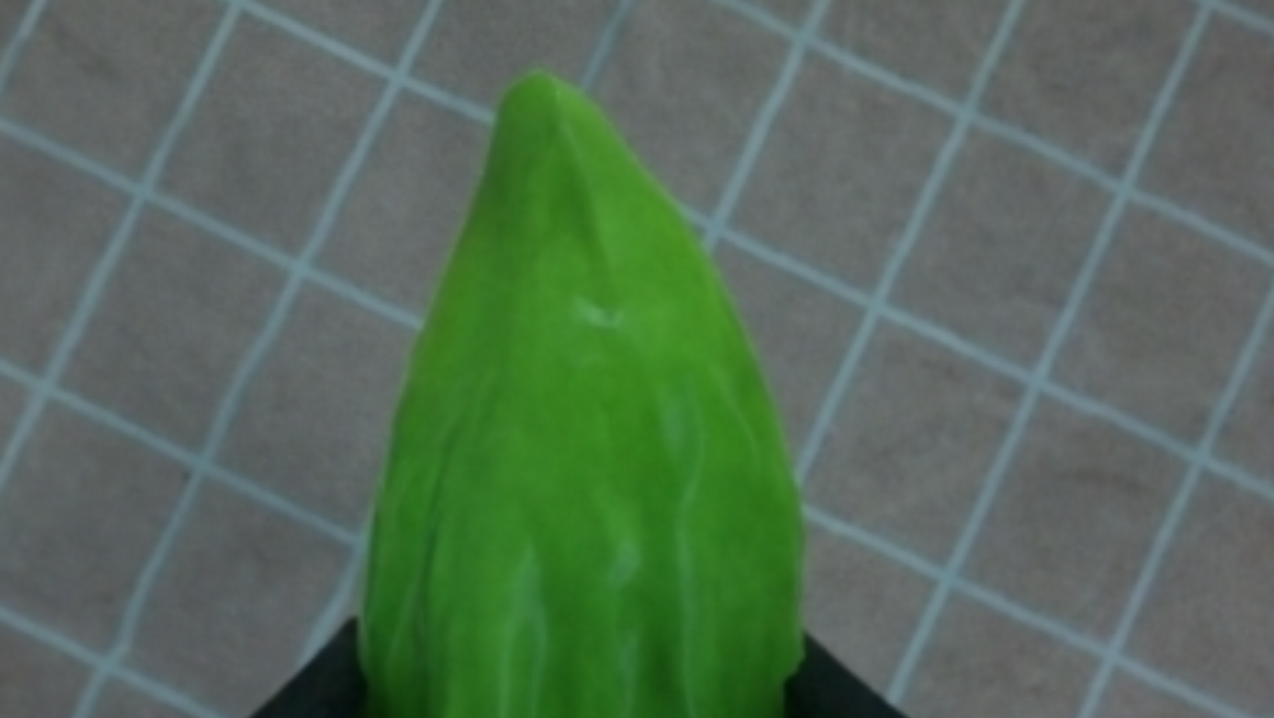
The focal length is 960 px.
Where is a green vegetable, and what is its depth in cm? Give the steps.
Position in the image: (593, 348)
Edge pixels: (367, 537), (804, 537)
Size in the image = 804 − 367 = 437 px
True size ≈ 4.3 cm
Depth = focal length × true size ÷ size in the image = 960 × 4.3 ÷ 437 = 9.4 cm
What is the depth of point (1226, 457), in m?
0.21
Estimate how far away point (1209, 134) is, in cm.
21.4
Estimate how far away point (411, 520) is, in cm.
9.0
